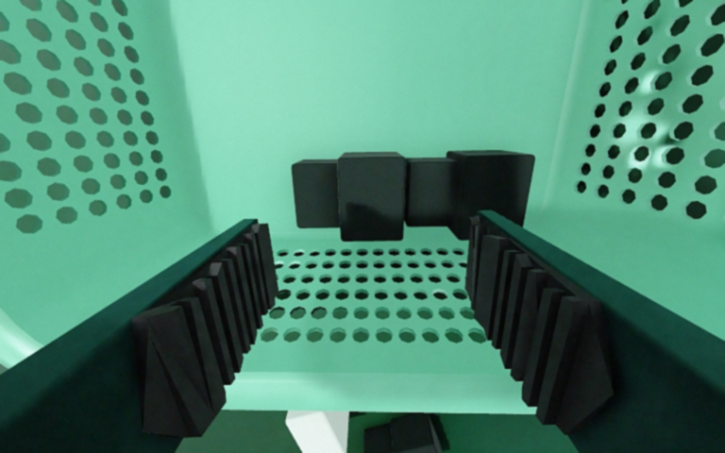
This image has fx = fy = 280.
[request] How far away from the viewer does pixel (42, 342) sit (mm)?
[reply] Its depth is about 108 mm.
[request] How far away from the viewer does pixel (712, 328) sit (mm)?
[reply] Its depth is about 105 mm.
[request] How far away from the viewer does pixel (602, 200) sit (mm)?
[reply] Its depth is about 150 mm.
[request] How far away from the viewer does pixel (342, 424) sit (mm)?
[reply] Its depth is about 217 mm.
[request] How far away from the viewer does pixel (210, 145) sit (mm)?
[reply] Its depth is about 176 mm.
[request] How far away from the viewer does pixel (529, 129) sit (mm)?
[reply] Its depth is about 170 mm.
